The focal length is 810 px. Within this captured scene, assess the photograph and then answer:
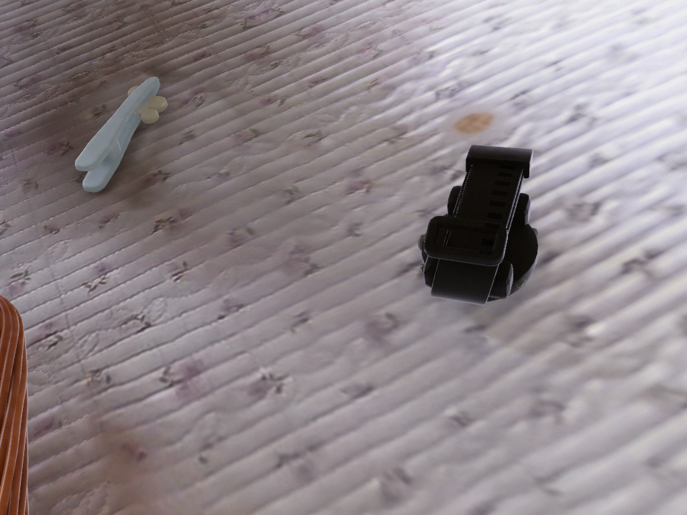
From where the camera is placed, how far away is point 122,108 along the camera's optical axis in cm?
45.7

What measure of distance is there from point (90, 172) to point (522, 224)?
0.234 metres

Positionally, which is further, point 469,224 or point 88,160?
point 88,160

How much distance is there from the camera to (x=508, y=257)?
0.340 meters

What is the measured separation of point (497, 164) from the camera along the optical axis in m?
0.317

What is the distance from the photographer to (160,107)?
1.543ft

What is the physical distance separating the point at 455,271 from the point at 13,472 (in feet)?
0.558

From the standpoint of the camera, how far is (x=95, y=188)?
431 millimetres

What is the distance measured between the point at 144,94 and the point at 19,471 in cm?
27.3

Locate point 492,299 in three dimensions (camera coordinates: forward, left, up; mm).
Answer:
(340, -63, -18)

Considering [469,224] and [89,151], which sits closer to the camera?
[469,224]

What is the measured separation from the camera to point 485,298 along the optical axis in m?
0.317

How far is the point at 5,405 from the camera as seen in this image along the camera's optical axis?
266 millimetres

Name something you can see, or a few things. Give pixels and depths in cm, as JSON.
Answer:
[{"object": "light blue hair clip", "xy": [102, 163], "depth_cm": 44.2}, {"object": "black wristwatch", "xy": [466, 243], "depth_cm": 30.3}]

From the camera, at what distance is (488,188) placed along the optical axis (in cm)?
30.9

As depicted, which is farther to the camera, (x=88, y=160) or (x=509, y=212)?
(x=88, y=160)

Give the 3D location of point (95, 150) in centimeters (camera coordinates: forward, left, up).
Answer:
(43.1, 13.2, 5.7)

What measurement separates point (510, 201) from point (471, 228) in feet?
0.059
